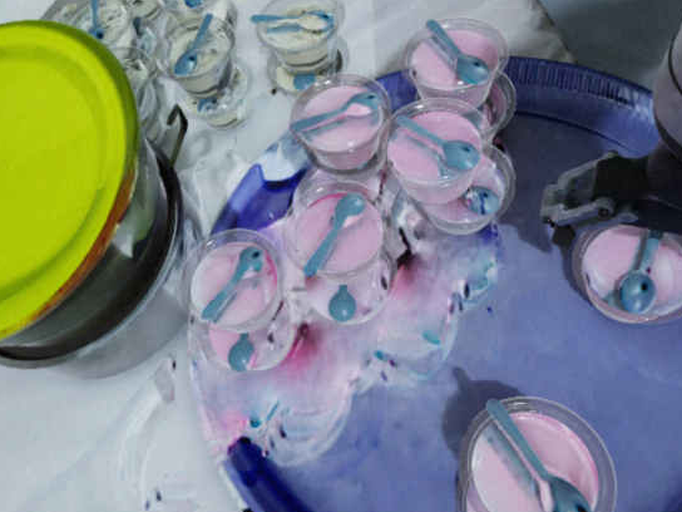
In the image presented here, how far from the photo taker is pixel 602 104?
20.07 inches

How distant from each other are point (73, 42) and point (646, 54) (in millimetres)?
672

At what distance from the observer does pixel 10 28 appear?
422 mm

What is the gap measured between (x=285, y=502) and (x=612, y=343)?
0.858 ft

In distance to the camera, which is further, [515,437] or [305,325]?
[305,325]

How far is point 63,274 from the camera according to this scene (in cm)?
35.2

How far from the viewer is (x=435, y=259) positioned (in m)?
0.504

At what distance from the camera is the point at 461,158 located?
41.1 centimetres

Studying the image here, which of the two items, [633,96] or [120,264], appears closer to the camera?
[120,264]

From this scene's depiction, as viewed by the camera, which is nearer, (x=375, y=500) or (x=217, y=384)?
(x=375, y=500)

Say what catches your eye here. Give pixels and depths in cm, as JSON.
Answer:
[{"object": "dessert cup", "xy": [206, 72], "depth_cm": 50.6}, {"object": "pink jelly cup", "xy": [537, 481], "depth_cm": 34.8}]

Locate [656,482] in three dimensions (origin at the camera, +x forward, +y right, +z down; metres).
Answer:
(0.414, 0.200, 0.144)

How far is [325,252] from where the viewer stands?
42.0 cm

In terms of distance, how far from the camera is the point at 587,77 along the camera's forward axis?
50.6 cm

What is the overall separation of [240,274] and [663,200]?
0.261 m

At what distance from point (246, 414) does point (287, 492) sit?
0.218ft

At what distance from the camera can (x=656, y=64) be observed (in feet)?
2.481

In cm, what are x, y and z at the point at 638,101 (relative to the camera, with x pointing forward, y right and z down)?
(49.1, 23.4, -12.3)
